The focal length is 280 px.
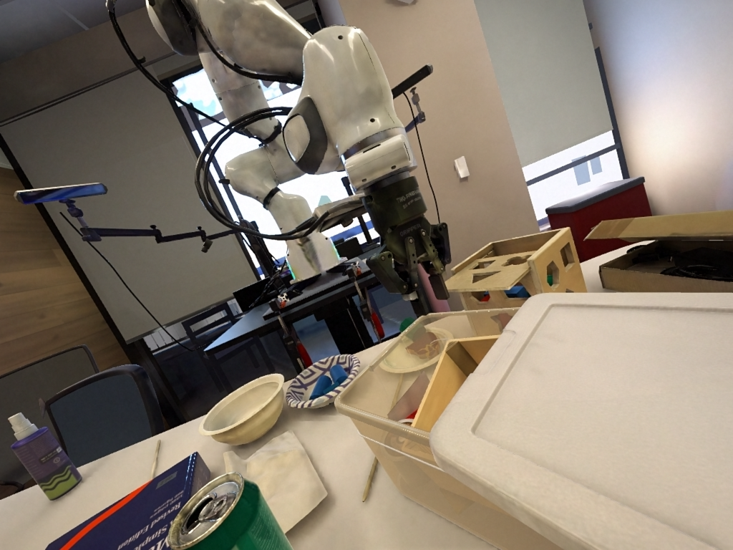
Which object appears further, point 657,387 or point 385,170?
point 385,170

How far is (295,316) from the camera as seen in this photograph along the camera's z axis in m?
0.659

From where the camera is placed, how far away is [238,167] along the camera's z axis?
0.727 m

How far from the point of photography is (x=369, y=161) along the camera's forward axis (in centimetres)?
27.1

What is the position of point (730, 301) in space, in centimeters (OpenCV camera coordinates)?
(24.2, 1.7, 18.4)

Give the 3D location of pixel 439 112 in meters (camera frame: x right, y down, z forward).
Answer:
(0.413, -0.923, 1.576)

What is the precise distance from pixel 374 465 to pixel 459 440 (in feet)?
0.681

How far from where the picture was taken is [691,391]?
14.6 cm

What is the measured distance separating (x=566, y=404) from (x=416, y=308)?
216 mm

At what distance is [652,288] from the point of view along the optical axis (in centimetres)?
41.5

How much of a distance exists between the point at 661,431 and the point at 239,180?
2.742 ft

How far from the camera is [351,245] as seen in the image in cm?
133.8

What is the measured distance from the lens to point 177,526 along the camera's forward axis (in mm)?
203

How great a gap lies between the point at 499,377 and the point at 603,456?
0.234ft

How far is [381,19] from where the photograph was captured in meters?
1.484

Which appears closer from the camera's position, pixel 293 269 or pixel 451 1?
pixel 293 269

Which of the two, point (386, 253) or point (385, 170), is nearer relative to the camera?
point (385, 170)

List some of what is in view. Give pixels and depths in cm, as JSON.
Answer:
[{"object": "white bowl", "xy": [255, 402], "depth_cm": 56.9}, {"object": "spray bottle", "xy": [44, 449], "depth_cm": 55.7}]
